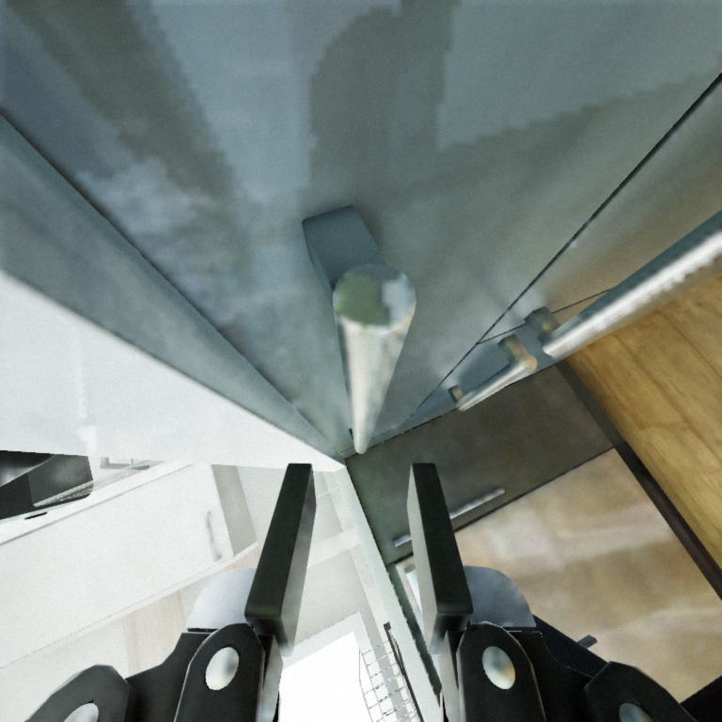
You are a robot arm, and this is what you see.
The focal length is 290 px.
How far from the camera would you say the spot at (464, 344) is, in meters?
Answer:
0.222 m
Hey, which is nearer the camera, the cabinet door at (159, 541) or the spot at (487, 223)?
Answer:
the spot at (487, 223)
What's the range from the camera to the spot at (443, 369), in meters?
Answer:
0.276 m
What distance separates the spot at (456, 521) from the cabinet door at (159, 541), in meters?
Answer:
1.099 m
Say how much deeper the spot at (102, 502) sits than the spot at (237, 321). Give it in meters.
Answer:
1.058 m
Judge whether the spot at (499, 213) lies more than 0.19 m away from the camera.
Answer:
nope
how far away is the spot at (456, 521) from the camera in this shot
Give it in meters.
Answer:
0.799 m
How far is the spot at (499, 213) located from the spot at (487, 223), in meters?
Answer:
0.004 m
